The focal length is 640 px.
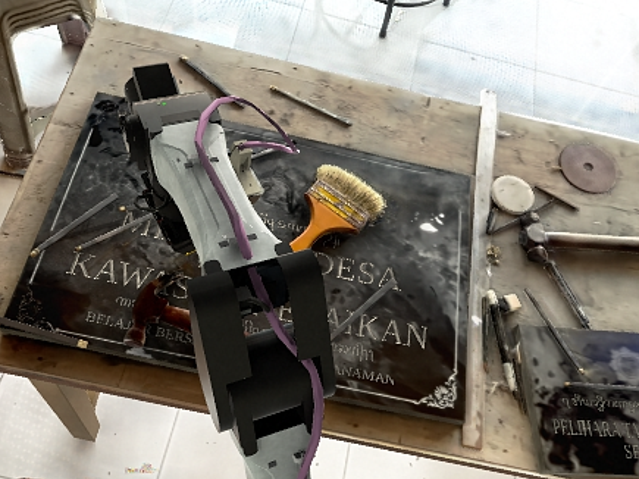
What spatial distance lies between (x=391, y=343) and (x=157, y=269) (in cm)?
33.1

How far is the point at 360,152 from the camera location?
101.4cm

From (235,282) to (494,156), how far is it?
0.744 m

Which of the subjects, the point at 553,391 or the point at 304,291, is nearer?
the point at 304,291

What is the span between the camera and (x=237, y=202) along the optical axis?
19.12 inches

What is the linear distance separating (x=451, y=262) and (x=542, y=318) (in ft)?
0.493

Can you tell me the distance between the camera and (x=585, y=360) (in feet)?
2.957

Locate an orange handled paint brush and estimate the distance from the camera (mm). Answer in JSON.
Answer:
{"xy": [343, 206], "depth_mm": 935}

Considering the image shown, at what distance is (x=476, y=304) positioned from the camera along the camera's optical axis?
3.059 ft

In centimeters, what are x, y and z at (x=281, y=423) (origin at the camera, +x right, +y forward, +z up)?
(-2.9, 47.9, -14.0)

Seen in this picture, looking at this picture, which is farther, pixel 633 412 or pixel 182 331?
pixel 633 412

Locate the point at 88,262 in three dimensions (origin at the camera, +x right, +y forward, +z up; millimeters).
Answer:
(-308, 844, -30)

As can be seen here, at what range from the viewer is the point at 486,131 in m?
1.102

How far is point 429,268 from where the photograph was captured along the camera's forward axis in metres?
0.931

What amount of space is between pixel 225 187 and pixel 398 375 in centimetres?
44.8

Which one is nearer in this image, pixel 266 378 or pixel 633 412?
pixel 266 378

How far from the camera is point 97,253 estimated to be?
852 millimetres

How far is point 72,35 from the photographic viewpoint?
1.877 meters
